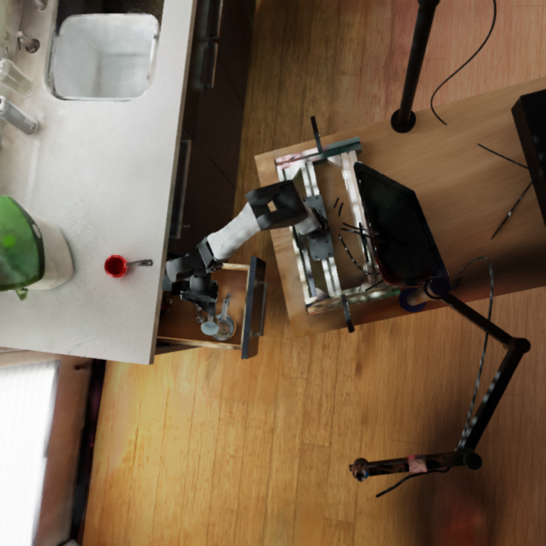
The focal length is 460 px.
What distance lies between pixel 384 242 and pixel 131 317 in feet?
2.59

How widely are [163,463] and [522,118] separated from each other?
6.913 feet

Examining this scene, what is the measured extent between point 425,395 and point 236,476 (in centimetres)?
97.3

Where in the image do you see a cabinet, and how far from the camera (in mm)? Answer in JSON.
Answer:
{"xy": [226, 114], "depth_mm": 2019}

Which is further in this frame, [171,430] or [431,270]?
[171,430]

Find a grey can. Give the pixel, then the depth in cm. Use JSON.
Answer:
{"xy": [20, 124], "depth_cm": 148.5}

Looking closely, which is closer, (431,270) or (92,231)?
(431,270)

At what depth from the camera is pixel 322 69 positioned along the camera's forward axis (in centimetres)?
236.2

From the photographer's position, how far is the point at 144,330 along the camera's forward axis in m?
1.42

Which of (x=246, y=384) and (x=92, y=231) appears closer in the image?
(x=92, y=231)

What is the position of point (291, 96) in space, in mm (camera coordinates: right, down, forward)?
(93, -903, 2375)

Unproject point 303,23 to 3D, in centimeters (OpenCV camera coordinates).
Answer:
(16.0, -129.3, 240.3)

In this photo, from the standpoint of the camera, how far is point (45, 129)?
5.089 ft

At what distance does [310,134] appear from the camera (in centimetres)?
233.8

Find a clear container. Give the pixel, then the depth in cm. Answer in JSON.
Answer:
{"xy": [8, 78], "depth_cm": 145.9}

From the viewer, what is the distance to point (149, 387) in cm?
234.8

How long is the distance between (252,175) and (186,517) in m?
1.72

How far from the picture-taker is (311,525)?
2.15 m

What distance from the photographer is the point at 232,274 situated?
1.55 metres

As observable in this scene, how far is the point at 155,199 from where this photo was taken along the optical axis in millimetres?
1459
